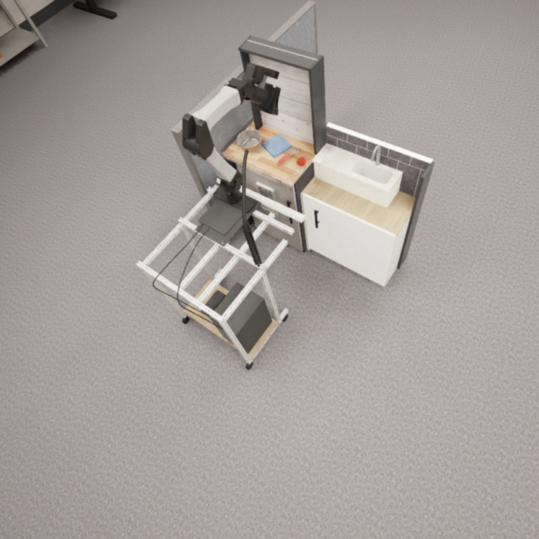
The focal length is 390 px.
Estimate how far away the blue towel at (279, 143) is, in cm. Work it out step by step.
Real size ≈ 10.7 cm
Edges: (267, 151), (286, 139)
Size in pixels = √((286 - 267)² + (151 - 139)²) = 22 px
Depth = focal length · real size / size in pixels = 390 · 10.7 / 22 = 189.7 cm
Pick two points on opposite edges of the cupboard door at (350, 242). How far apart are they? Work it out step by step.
Real size ≈ 45.8 cm
Edges: (306, 222), (390, 260)
Size in pixels = √((390 - 306)² + (260 - 222)²) = 92 px
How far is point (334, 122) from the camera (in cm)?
268.0
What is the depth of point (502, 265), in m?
1.980
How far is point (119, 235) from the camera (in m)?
2.468
